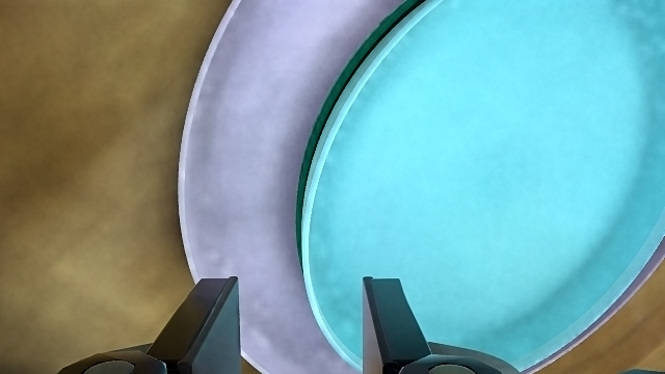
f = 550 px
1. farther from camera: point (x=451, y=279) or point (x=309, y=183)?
point (x=451, y=279)
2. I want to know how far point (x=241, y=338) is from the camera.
215 millimeters
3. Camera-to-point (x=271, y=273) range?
223 millimeters
